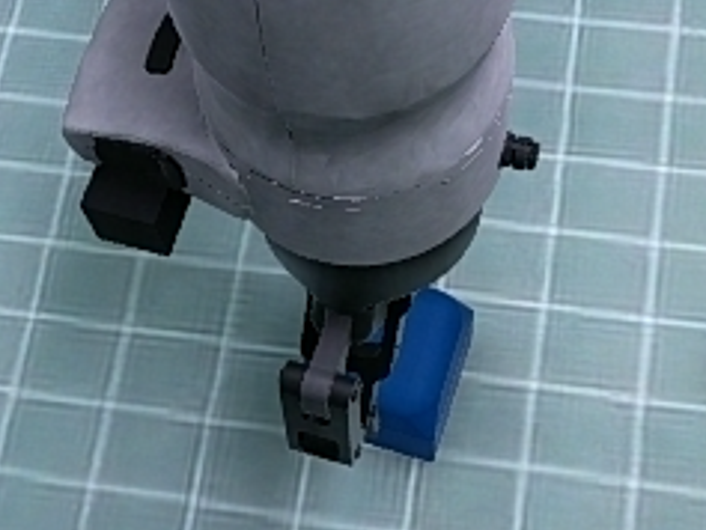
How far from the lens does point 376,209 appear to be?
376 mm

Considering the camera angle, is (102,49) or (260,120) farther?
(102,49)

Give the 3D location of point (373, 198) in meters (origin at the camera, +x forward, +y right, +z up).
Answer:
(0.370, 0.005, 0.018)

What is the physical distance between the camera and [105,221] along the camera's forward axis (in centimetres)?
43.3

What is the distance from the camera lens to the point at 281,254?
0.450 m

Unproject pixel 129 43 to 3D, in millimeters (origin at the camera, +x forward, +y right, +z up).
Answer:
(417, -67, 67)

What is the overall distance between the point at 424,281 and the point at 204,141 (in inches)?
3.81

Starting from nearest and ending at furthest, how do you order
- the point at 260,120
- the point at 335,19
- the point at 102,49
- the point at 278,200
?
the point at 335,19
the point at 260,120
the point at 278,200
the point at 102,49

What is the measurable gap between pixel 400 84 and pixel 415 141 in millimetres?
37

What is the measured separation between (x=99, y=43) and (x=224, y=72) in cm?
10.7

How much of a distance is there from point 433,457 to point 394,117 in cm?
31.1

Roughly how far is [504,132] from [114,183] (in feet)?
0.396

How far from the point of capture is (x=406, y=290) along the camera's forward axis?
0.451m

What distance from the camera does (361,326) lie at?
0.469 m

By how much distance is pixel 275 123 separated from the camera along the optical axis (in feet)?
1.140

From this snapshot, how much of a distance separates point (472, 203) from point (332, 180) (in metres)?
0.058

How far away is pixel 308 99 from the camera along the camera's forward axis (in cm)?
32.3

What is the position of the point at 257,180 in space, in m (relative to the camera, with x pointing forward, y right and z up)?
(0.378, -0.026, 0.023)

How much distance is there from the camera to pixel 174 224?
442 millimetres

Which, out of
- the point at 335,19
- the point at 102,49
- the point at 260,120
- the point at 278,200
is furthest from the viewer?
the point at 102,49

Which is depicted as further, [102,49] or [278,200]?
[102,49]

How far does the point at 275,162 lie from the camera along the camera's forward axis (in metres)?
0.364
